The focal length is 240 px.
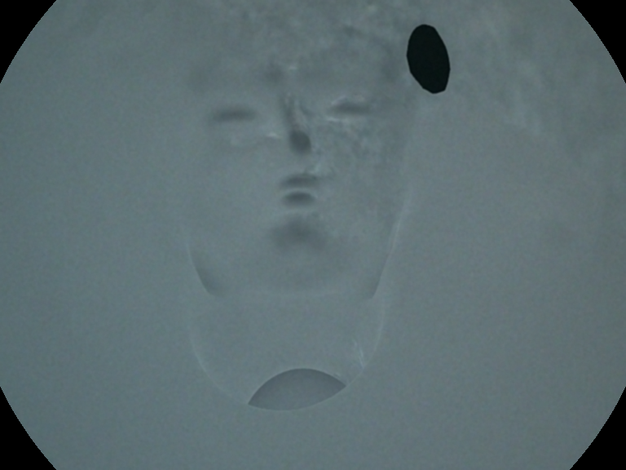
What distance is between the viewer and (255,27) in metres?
0.086

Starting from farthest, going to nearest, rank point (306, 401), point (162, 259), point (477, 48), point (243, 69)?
point (306, 401) > point (243, 69) > point (162, 259) > point (477, 48)

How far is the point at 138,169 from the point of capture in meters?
0.073

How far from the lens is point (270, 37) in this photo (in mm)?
92

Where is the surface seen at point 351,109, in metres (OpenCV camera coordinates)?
(0.020, -0.066, 0.113)

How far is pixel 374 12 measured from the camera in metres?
0.071

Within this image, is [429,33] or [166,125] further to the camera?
[166,125]

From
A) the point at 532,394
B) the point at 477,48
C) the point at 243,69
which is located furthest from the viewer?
the point at 243,69

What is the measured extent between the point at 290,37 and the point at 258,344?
0.170 m

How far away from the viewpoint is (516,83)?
1.42 inches

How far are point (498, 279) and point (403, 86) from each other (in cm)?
8.9

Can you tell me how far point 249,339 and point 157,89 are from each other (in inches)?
5.22

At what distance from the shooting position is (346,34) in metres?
0.088

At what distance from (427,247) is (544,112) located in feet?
0.173

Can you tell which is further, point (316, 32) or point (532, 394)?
point (316, 32)

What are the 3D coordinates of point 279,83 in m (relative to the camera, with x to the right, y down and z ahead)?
(-0.018, -0.082, 0.111)

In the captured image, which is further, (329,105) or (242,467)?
(329,105)

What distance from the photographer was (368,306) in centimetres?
9.6

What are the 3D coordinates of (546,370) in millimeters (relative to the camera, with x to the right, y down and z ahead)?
(38, 22, 21)

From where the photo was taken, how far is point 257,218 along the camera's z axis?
0.518ft

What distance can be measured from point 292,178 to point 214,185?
0.180ft

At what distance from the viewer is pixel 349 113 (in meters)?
0.113

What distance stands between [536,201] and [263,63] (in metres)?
0.130
